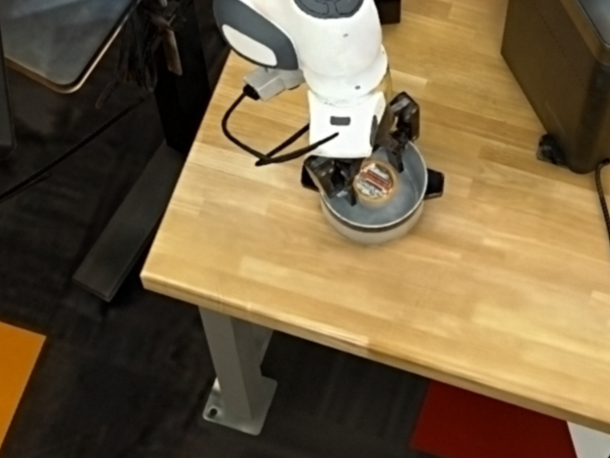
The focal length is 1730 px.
Operator: How much distance separates the camera from the black coffee machine @ [572, 15] (m)? Digits only.
Robot: 1.78
Operator: How far apart, point to point, are the coffee machine power cord @ [601, 165] and the black coffee machine @ [572, 15] (m)? Digits only.
Robot: 0.27
Operator: Check which of the spot at pixel [77, 250] and the spot at pixel [212, 241] is farther from the camera.
Robot: spot at pixel [77, 250]
